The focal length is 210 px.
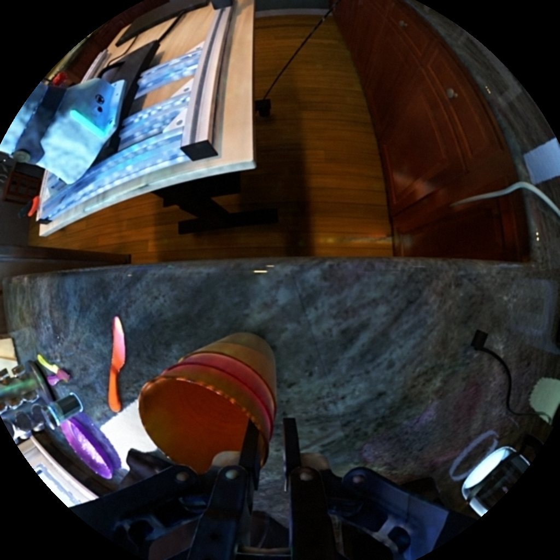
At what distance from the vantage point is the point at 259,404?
9.7 centimetres

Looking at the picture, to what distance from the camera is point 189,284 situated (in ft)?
0.690

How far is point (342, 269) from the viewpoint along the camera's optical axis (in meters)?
0.197

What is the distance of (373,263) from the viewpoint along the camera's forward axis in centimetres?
19.6

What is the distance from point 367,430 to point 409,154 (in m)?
0.907

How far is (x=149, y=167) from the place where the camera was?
0.241 meters

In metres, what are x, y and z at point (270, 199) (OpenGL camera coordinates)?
(-0.049, 0.437, -1.104)

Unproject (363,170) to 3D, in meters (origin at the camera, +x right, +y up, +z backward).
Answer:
(0.480, 0.624, -1.053)

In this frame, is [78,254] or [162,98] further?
[78,254]

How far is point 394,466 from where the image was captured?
7.73 inches

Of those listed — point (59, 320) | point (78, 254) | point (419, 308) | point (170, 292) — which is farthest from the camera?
point (78, 254)

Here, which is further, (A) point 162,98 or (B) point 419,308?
(A) point 162,98

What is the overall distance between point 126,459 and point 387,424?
44.5cm

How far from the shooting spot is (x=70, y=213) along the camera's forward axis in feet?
0.915

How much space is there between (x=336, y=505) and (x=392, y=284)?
0.624ft

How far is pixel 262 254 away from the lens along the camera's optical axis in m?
1.117

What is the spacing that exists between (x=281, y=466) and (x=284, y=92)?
5.758 feet
